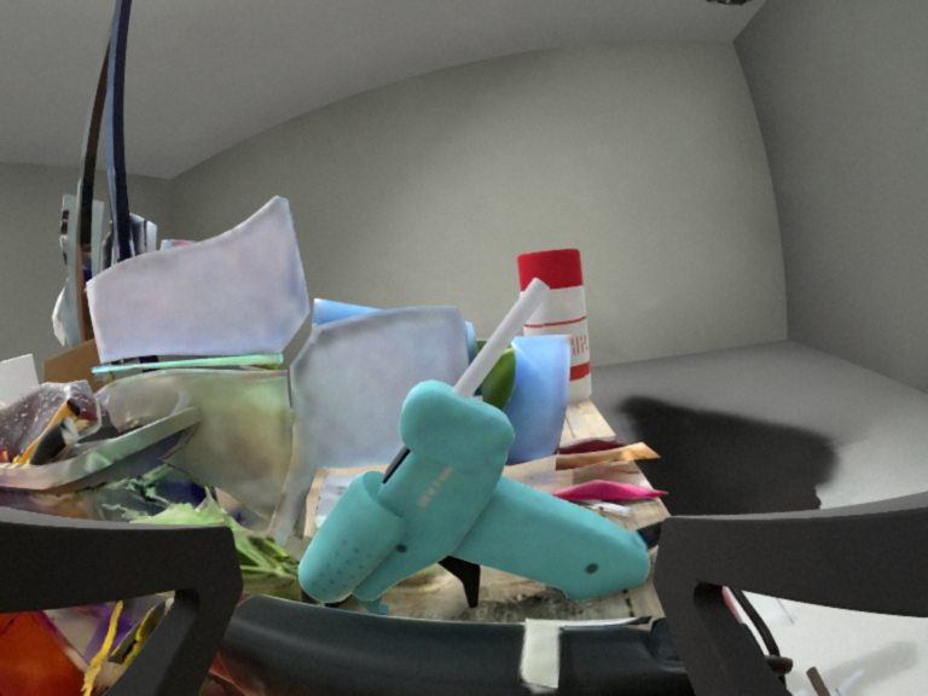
Question: Tell me whether the surface at 50,445 sits left of the fingers.
Answer: Yes.

Question: Gripper needs to go left or right to reach the pale curved sheets located at 265,293?
Answer: Left.

Question: How much further along its pointing direction must the tool tip go to reach the level of the teal glue gun located at 462,489?
Answer: 8.8 centimeters.

Question: How far is it from the fingertips to the surface at 87,399?
Answer: 30.1 centimeters.

Question: In this wrist-cam shot, is the bright pink ribbon located at 581,491 on the left or the right side of the fingers?
Answer: Right.

Question: teleop check: sideways distance from claw to the teal glue gun located at 462,489?
Answer: Right 0.3 centimeters.

